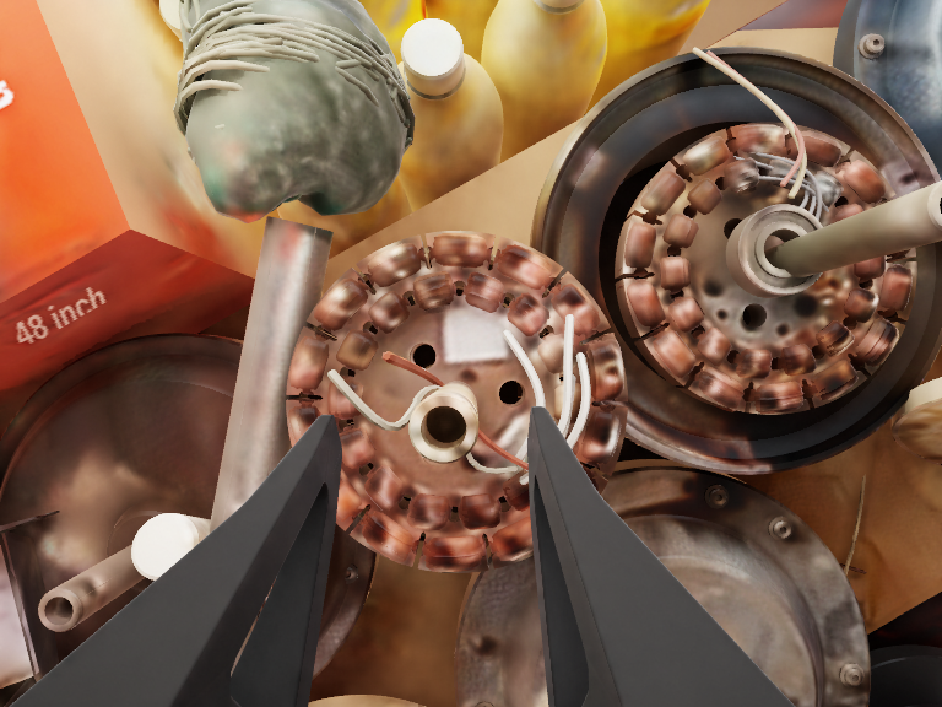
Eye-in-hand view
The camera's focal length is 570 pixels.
sideways move to the wound stator at [802, 355]:
right 145 mm
the green headed pole at [331, 70] left-right relation to gripper:
left
fingertip-to-pixel [282, 291] lateral offset:
left 61 mm
pixel [193, 247] horizontal offset from tool tip:
left 111 mm
fingertip distance (pixel [107, 248]):
150 mm
